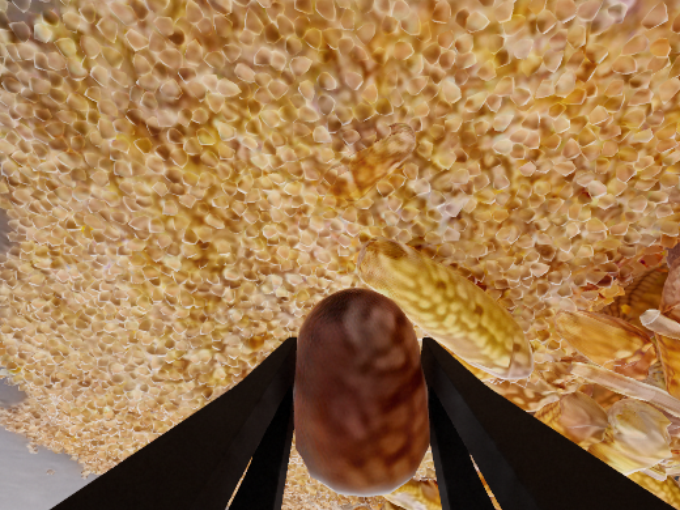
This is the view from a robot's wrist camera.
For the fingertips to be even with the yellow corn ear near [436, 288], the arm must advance 4.6cm.
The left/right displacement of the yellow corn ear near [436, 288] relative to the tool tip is 3.4cm right.
